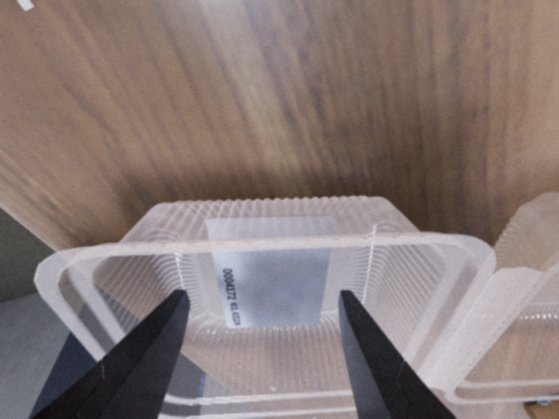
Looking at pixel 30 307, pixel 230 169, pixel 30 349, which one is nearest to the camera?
pixel 230 169

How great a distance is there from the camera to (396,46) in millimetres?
97

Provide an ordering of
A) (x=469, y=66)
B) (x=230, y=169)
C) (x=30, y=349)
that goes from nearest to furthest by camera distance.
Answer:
(x=469, y=66) → (x=230, y=169) → (x=30, y=349)

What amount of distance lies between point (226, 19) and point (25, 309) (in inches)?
75.17

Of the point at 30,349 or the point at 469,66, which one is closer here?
the point at 469,66

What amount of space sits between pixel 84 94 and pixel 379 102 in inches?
3.73

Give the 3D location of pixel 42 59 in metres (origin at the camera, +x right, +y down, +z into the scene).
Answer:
(-0.069, -0.044, 0.099)

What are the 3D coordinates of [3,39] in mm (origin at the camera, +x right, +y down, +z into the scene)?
(-77, -48, 95)

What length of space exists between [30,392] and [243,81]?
1531mm

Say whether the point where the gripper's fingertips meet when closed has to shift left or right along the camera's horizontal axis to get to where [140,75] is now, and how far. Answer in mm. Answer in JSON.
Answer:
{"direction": "left", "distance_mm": 37}

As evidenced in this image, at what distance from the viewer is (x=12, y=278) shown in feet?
5.003

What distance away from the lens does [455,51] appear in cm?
9.8

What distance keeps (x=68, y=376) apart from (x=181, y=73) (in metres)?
0.460

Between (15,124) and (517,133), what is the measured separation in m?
0.175

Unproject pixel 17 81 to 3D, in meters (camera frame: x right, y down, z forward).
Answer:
(-0.079, -0.039, 0.103)

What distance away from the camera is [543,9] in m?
0.091

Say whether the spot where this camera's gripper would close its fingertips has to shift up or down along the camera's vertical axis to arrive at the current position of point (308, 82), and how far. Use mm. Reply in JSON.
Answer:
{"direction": "up", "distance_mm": 73}

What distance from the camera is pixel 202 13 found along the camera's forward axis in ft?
0.299

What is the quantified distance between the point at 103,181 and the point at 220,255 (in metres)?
0.056

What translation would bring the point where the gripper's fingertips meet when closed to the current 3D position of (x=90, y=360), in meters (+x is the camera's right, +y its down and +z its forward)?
(-0.229, 0.157, 0.293)

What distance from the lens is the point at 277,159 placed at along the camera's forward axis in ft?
0.403

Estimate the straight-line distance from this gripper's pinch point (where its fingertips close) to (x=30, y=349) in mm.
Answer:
1638

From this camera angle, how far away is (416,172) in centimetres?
12.8

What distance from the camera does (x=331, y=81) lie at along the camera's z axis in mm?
104

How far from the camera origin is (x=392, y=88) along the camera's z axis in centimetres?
10.6

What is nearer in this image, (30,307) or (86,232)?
(86,232)

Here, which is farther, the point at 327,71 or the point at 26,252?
the point at 26,252
